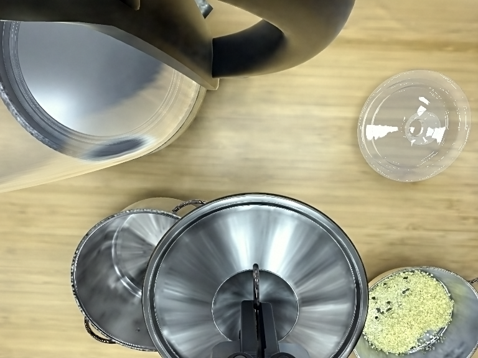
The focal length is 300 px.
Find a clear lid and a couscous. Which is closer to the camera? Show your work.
Clear lid: pixel (430, 125), depth ~ 23.1 cm
Couscous: pixel (416, 287), depth ~ 28.5 cm
Comparison: 23.1 < 28.5
Closer to the camera: clear lid
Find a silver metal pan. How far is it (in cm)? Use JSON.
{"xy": [457, 331], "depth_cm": 28.7}
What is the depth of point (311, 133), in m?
0.263
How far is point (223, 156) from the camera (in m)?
0.268
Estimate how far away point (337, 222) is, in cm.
27.8
